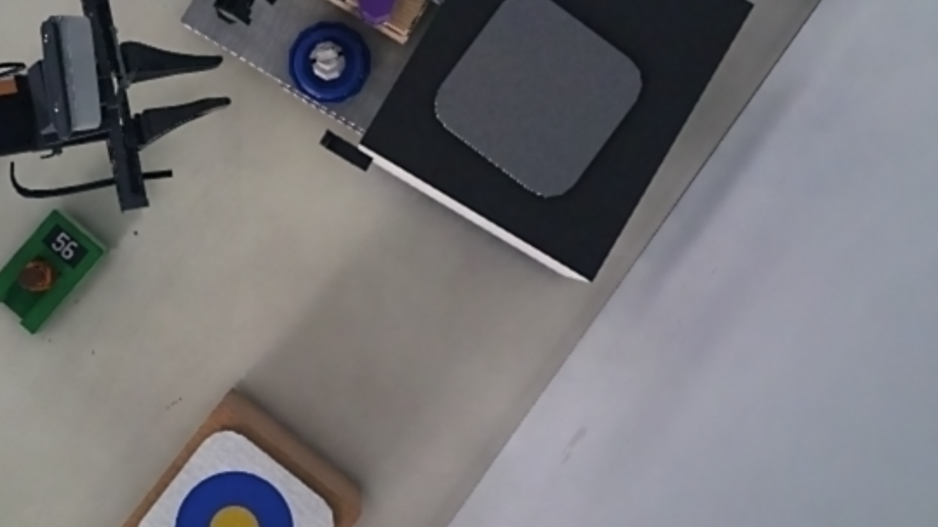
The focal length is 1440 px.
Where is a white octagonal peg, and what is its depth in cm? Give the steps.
Location: (347, 61)
Edges: (294, 64), (363, 64)
Size in the image = 363 - 294 = 69 px
Real size: about 5.6 cm
Distance from the camera = focal length * real size / size in the image = 1440 * 5.6 / 69 = 116.9 cm
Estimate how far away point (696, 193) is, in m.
1.184
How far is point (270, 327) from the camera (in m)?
1.226
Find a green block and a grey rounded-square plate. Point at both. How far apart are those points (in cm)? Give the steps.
Green block: at (68, 240), depth: about 119.6 cm
Grey rounded-square plate: at (514, 75), depth: about 106.3 cm
Difference across the image: about 38.1 cm
Depth difference = 119.6 - 106.3 = 13.3 cm
Straight-line distance = sqrt(difference across the image^2 + depth difference^2) = sqrt(38.1^2 + 13.3^2) = 40.4 cm
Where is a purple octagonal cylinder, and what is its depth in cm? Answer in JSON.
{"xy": [381, 9], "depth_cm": 108.7}
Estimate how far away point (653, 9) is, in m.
1.070
